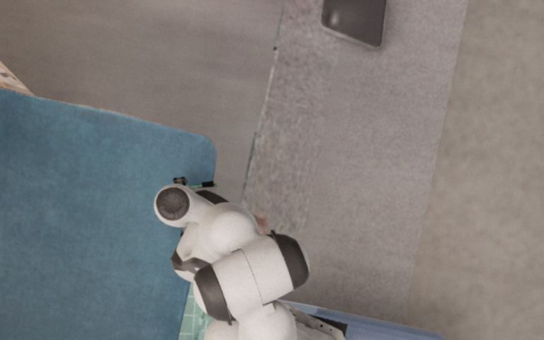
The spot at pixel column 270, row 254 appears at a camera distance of 3.12 metres.
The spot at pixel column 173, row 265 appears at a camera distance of 3.51 metres.
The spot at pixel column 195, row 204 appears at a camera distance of 3.47 metres.
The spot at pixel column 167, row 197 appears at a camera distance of 3.46 metres.
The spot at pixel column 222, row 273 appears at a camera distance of 3.11 metres.
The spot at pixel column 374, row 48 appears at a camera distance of 4.50 metres.
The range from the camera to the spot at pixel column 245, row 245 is 3.16 metres.
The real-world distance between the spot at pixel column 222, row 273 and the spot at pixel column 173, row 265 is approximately 0.41 metres.
